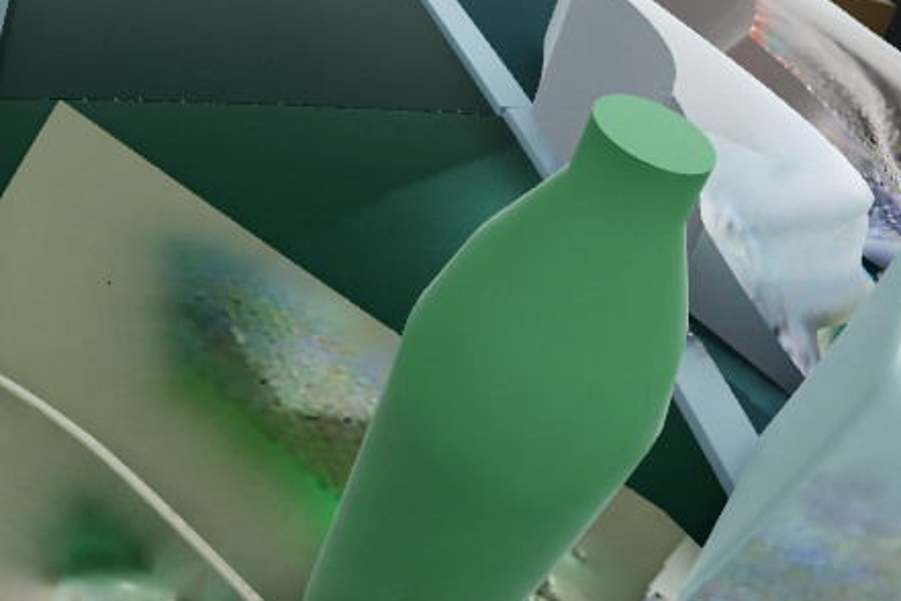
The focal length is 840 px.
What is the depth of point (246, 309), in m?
0.41
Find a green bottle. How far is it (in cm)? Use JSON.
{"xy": [554, 364], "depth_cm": 15.6}
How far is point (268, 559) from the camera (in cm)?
30.9
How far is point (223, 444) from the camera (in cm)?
34.8
